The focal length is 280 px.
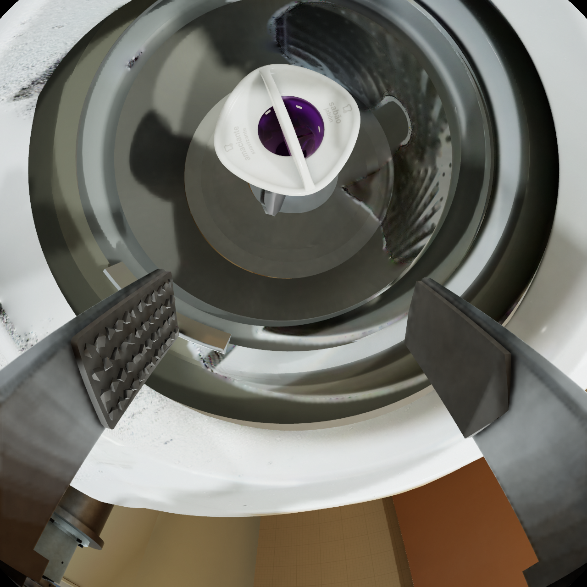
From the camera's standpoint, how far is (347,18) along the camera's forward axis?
10.16 inches

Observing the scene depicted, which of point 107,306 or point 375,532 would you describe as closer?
point 107,306

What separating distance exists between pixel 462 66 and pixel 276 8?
0.934 ft

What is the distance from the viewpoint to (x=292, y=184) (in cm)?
22.6

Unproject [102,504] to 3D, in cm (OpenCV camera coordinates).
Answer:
(-33.8, 37.3, 30.5)

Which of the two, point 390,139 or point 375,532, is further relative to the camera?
point 375,532

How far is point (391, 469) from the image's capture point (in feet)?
0.597

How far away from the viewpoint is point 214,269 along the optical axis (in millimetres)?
538

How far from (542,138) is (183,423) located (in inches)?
16.57

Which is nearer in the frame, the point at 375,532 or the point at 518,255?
the point at 518,255

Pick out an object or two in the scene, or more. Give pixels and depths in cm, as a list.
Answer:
- white plastic container [308,136]: 27.1 cm

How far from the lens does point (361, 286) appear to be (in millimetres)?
463

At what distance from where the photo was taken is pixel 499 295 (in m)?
0.212

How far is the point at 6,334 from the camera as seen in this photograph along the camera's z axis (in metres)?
0.131

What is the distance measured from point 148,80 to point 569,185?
0.519 meters

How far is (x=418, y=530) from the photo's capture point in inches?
44.31

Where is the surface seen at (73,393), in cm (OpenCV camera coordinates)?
(-4.4, 2.0, 4.1)

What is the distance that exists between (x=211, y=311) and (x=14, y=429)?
0.266 meters
